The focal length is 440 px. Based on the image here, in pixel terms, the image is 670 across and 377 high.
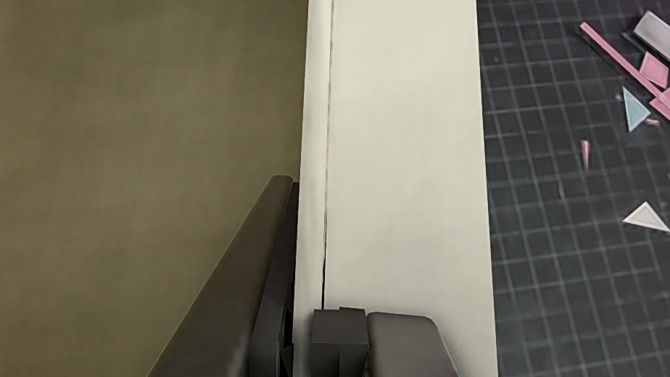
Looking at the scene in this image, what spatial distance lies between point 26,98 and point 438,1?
144 millimetres

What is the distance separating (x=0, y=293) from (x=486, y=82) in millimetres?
186

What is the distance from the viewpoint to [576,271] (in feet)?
0.556

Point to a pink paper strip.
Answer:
(594, 35)

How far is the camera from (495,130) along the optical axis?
0.181 meters

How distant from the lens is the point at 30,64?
14.1cm

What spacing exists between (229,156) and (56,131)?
55 mm

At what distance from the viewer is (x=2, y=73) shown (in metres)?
0.140

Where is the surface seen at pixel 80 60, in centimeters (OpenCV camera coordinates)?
(-8.2, -4.1, 14.1)

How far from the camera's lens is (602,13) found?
0.202 m

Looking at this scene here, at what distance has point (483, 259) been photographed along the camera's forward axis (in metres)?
0.035

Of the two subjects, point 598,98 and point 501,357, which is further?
point 598,98

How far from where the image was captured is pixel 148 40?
144 millimetres

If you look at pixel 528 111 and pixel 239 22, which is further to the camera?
pixel 528 111

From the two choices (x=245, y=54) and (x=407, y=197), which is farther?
(x=245, y=54)

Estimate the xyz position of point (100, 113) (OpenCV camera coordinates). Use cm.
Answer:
(-7.3, -2.3, 13.7)

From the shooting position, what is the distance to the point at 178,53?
0.468 ft
